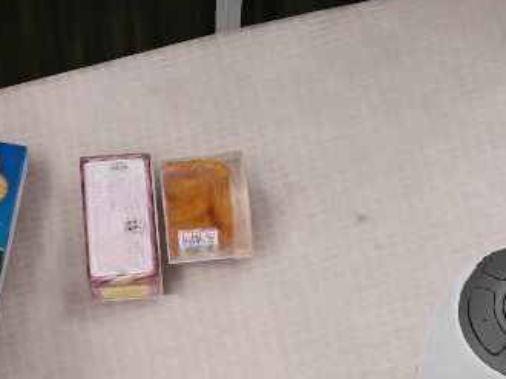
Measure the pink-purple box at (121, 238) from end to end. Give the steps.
Real span ≈ 11.1 cm
Edge pixels: (115, 155), (126, 299)
Span in pixels = sqrt((126 - 115)^2 + (299 - 155)^2) = 144 px
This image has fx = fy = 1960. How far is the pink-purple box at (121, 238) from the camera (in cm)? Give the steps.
Distance = focal length * real span / span in pixels = 1960 * 11.1 / 144 = 151.1 cm
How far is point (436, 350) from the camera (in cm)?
86.1
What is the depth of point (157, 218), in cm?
153.9
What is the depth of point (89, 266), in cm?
147.8
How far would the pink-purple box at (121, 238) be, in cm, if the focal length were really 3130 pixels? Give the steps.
Distance = focal length * real span / span in pixels = 3130 * 11.1 / 144 = 241.3 cm
